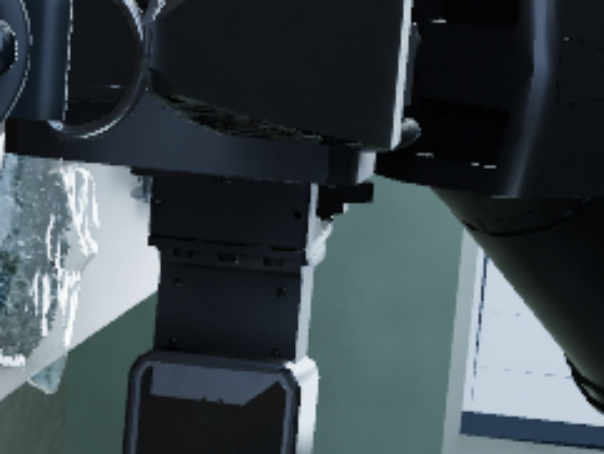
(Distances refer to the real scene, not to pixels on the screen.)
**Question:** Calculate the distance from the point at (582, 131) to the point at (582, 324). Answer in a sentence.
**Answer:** The 3D distance between the point at (582, 131) and the point at (582, 324) comes to 15.0cm.

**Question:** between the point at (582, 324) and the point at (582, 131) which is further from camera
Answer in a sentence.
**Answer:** Between the point at (582, 324) and the point at (582, 131), the object deeper in the scene is the point at (582, 324).

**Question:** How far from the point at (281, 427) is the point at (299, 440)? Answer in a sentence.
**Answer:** The segment joining the point at (299, 440) and the point at (281, 427) has a length of 0.7cm.

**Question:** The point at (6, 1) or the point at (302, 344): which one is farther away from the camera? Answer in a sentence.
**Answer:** Of the two, the point at (6, 1) and the point at (302, 344), the farther is the point at (302, 344).

